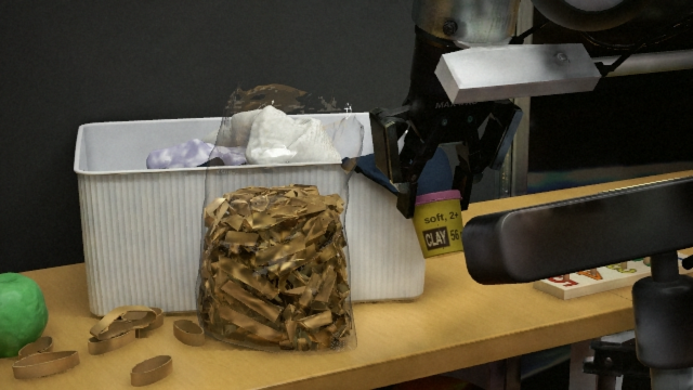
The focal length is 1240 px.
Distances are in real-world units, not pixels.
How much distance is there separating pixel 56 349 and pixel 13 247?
0.329 m

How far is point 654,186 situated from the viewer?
1.736 ft

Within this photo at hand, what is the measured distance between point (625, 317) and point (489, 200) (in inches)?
19.05

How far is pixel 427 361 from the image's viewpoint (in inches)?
48.05

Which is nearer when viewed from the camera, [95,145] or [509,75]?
[509,75]

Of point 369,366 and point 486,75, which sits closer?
point 486,75

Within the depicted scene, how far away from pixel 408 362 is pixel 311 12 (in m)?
0.609

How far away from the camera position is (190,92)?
1590mm

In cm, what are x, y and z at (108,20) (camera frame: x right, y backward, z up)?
(-29.0, -151.7, 21.4)

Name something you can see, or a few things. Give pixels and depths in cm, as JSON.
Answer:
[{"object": "brown ring", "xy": [118, 330], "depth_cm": 122.8}, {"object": "small yellow tub", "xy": [432, 224], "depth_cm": 110.3}]

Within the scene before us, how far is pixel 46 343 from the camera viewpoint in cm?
122.1

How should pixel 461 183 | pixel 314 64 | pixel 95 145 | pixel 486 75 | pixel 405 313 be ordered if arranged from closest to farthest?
pixel 486 75 → pixel 461 183 → pixel 405 313 → pixel 95 145 → pixel 314 64

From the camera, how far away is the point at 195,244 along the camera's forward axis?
1.296m

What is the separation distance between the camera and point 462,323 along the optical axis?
129.4 cm

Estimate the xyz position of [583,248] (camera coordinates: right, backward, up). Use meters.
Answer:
(0.098, -0.512, -0.022)

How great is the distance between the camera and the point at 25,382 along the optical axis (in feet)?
3.735

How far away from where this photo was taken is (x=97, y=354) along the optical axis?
1.205 m

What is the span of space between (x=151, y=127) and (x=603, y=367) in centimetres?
68.9
